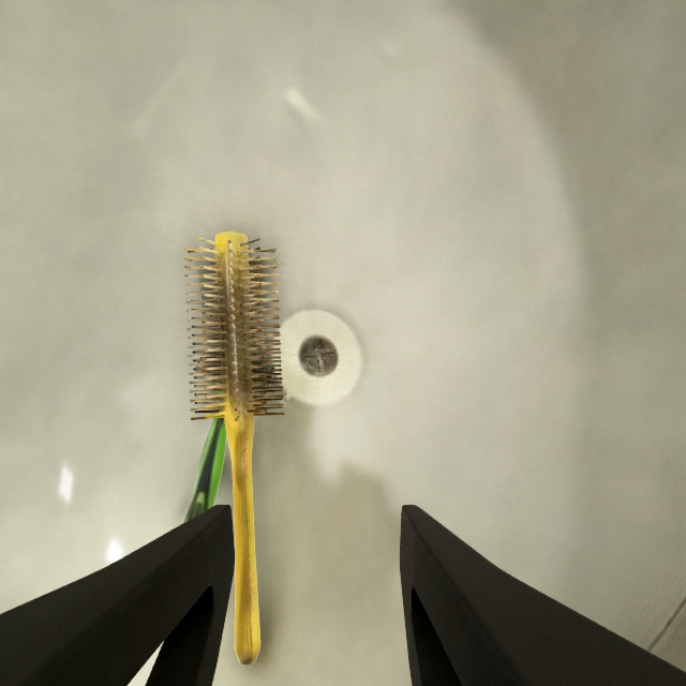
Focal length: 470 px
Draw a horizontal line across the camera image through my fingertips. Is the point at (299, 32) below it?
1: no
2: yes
1
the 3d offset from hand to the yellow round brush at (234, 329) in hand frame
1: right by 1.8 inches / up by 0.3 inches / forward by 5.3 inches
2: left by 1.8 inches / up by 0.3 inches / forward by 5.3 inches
2
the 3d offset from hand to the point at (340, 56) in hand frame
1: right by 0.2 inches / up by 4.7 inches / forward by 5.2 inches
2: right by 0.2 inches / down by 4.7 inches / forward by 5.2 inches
1
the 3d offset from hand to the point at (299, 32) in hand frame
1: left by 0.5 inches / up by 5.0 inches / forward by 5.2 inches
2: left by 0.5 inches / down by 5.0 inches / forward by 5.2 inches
1
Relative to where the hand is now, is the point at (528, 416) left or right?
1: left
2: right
2
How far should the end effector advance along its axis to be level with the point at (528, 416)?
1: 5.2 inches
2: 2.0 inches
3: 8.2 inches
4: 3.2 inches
4
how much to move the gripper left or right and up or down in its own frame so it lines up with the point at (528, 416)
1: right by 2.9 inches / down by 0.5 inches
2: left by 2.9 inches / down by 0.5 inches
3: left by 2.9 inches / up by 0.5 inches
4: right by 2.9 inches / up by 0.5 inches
1
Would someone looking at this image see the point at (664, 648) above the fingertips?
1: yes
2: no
2
